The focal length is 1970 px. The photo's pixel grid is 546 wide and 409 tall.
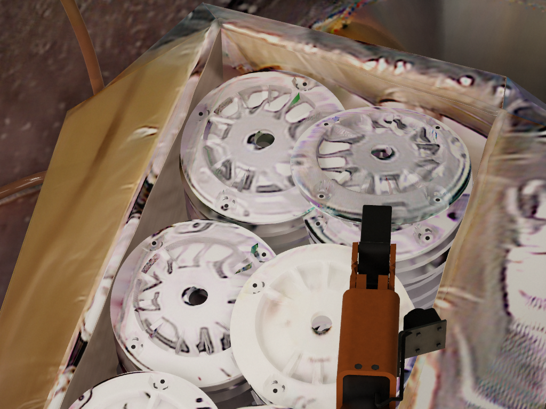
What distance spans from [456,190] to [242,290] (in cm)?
18.1

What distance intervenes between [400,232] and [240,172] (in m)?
0.138

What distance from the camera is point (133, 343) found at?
152.4 centimetres

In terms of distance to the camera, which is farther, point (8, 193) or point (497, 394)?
point (8, 193)

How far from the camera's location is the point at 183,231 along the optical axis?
1555mm

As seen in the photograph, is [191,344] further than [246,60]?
No

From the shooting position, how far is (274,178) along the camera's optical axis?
1571 millimetres

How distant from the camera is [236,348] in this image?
1.493 m

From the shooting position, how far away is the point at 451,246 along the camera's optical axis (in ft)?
4.938

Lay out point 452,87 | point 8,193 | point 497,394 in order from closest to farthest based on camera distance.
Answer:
point 497,394
point 452,87
point 8,193

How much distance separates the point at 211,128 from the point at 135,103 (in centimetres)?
6.7

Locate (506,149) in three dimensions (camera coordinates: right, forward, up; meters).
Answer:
(0.182, 1.543, 0.043)

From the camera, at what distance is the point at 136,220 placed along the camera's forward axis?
1.536m

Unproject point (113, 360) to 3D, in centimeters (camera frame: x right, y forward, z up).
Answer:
(-13.0, 161.4, -12.7)

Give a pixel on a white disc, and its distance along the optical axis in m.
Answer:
(386, 166), 1.514 m

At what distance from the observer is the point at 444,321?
1.387 meters

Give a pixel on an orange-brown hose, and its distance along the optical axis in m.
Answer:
(71, 6), 1.582 m

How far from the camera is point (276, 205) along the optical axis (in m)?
1.561

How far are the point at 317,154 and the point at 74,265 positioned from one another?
0.208m
